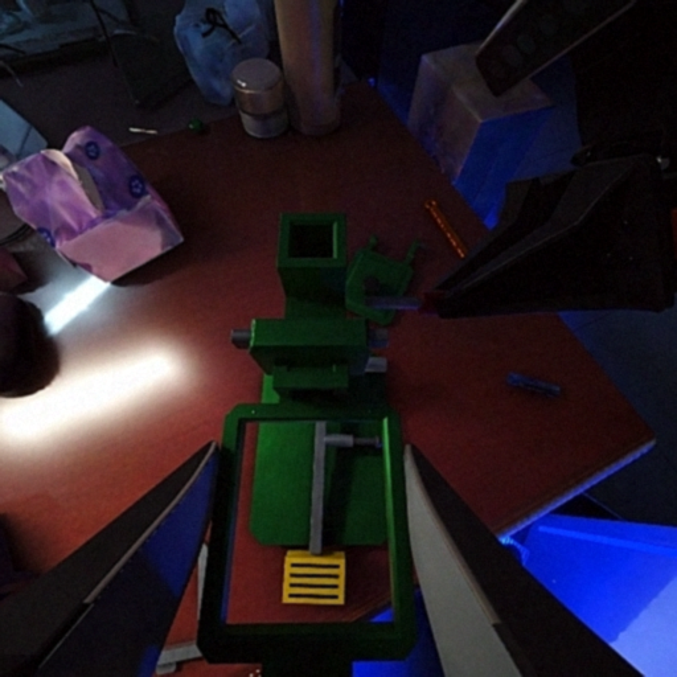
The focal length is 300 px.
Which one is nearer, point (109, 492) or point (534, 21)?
point (534, 21)

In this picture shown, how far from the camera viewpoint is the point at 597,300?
0.130m

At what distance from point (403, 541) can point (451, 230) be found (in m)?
0.339

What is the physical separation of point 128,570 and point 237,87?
0.461 meters

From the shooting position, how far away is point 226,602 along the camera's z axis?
88 millimetres

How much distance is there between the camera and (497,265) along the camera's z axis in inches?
5.15

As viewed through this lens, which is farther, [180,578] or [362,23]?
[362,23]

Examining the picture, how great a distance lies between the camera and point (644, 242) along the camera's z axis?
0.354 ft

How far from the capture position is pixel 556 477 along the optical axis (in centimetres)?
26.0

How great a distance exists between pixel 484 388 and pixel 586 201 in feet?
0.681

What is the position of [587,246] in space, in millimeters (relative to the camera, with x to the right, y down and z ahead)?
(106, -39, 129)

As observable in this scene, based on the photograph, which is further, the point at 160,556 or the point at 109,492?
the point at 109,492

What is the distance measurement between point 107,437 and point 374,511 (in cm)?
24.0

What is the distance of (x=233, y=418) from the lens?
103 millimetres

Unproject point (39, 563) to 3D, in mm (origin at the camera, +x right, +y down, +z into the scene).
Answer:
(-231, 174, 233)

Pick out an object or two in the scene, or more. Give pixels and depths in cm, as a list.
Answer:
- yellow grooved block [312,573]: 20.9 cm
- short cylindrical container [255,78]: 35.3 cm
- brown bottle [308,52]: 32.9 cm
- pink tissue box [110,236]: 28.8 cm
- grey forked lever [318,488]: 22.3 cm

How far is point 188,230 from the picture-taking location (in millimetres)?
353

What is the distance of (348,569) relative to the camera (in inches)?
9.22
